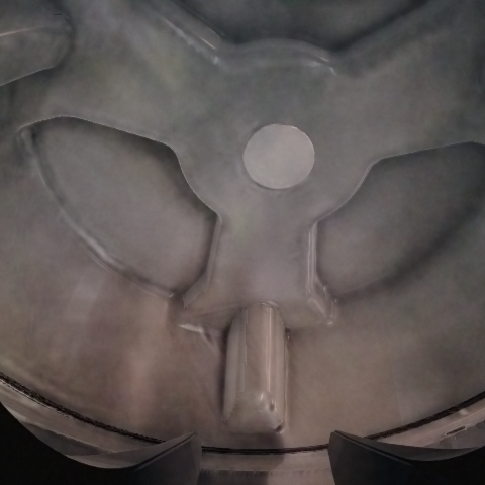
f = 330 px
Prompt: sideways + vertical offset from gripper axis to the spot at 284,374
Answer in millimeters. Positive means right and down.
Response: [+11, +10]

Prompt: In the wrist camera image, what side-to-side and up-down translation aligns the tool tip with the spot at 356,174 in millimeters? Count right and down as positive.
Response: [+34, -95]

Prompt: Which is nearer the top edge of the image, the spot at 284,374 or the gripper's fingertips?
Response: the spot at 284,374

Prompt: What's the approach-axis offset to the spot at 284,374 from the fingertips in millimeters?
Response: 55

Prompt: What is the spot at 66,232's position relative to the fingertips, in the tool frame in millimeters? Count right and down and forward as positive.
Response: [-99, -67, +60]

